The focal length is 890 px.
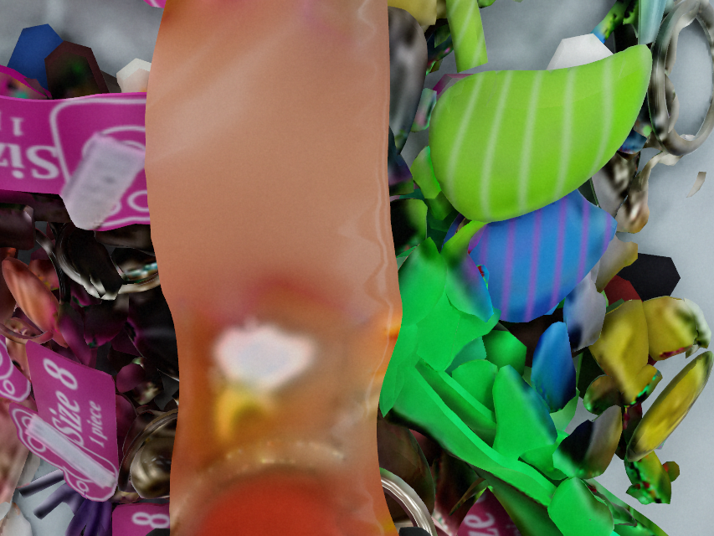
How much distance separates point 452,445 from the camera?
0.496 ft

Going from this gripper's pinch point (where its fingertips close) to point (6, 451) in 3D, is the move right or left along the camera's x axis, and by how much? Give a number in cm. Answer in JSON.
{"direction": "left", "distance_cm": 6.9}

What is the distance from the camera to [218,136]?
0.305ft

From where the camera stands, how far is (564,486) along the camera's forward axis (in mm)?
145

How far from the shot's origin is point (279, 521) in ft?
0.313

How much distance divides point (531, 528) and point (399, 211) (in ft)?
0.206

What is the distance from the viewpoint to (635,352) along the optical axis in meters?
0.170

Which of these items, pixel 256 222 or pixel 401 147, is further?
pixel 401 147

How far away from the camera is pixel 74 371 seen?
164mm

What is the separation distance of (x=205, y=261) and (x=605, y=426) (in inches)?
3.33

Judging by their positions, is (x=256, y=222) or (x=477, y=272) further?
(x=477, y=272)

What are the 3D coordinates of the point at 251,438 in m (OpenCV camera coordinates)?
(-0.011, 0.018, 0.095)

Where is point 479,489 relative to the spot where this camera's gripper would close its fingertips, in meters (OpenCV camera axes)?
(0.030, 0.003, 0.051)

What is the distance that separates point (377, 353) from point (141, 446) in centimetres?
8.9

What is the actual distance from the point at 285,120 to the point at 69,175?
6.7 centimetres

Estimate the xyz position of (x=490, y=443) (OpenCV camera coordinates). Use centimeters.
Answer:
(2.4, 3.2, 16.2)

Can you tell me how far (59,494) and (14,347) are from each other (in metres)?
0.043

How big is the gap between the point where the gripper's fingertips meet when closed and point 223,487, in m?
0.018

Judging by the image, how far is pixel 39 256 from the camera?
183 millimetres

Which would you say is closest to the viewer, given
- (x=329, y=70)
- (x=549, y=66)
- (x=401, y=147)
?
(x=329, y=70)

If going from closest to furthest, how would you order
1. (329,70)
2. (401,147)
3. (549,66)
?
(329,70), (401,147), (549,66)

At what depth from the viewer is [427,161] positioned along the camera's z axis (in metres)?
0.146

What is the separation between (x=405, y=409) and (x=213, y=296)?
59 mm

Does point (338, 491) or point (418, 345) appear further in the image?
point (418, 345)

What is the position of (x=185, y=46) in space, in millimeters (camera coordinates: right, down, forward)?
(-18, -23, 94)

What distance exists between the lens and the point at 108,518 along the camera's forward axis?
0.197 m
